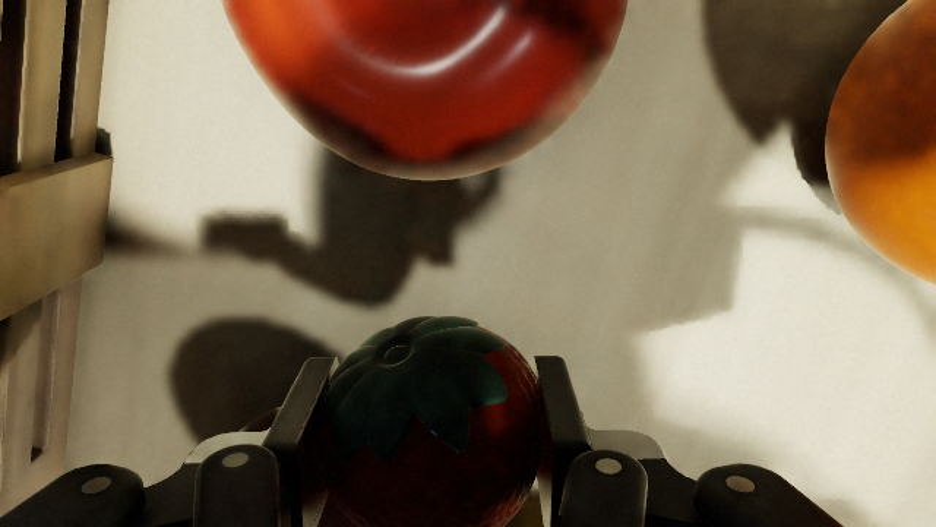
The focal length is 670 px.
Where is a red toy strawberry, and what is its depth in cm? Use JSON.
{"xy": [459, 456], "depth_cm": 11.6}
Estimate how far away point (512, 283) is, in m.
0.188
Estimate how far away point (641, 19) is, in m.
0.167
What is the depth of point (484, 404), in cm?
11.8
